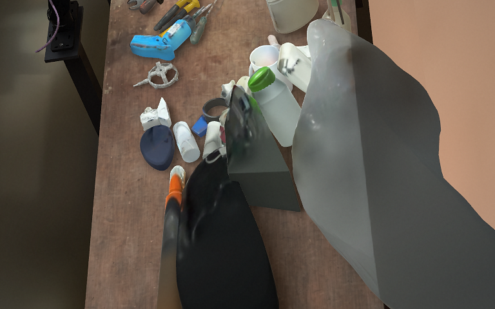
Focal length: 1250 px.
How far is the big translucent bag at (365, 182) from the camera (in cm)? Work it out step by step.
Physical size ≈ 35.3 cm
Endpoints: (306, 211), (438, 148)
Size in the image = √((438 − 306)² + (211 − 148)²) = 146 px
Depth = focal length × physical size ÷ size in the image = 1250 × 35.3 ÷ 146 = 302.2 cm
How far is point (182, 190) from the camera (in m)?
3.255
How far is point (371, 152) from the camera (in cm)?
295.4
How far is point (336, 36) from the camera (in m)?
3.163
